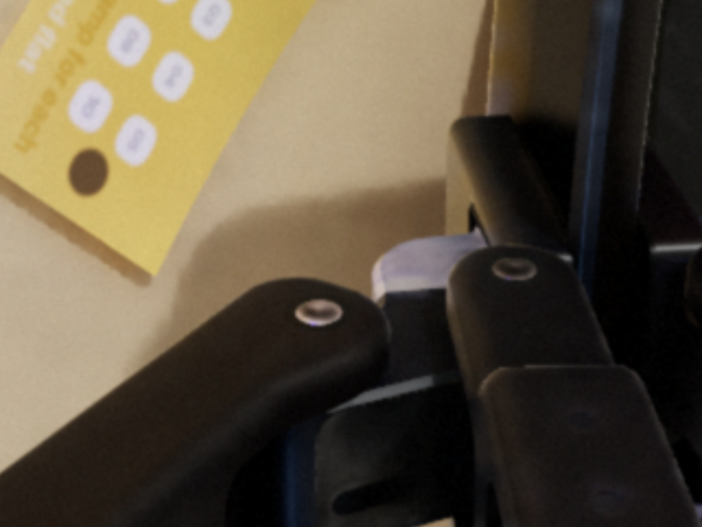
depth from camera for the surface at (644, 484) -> 9.4 centimetres.
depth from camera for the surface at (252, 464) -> 13.3 centimetres.
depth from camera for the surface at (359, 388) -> 12.0 centimetres.
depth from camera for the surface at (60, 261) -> 26.2 centimetres.
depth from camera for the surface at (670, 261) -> 13.8 centimetres.
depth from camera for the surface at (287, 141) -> 29.0 centimetres.
